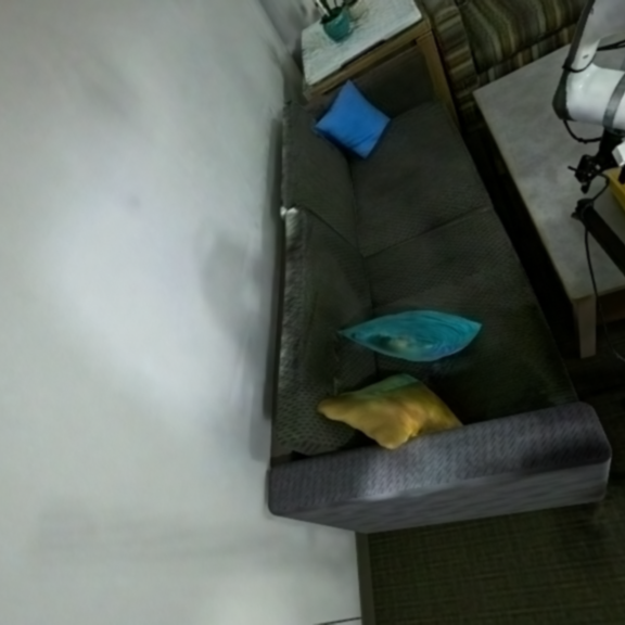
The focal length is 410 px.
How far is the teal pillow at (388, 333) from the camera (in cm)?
111.8
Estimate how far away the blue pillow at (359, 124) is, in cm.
182.7
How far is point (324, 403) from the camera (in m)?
1.01
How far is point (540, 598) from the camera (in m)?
1.18
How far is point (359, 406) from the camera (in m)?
0.97
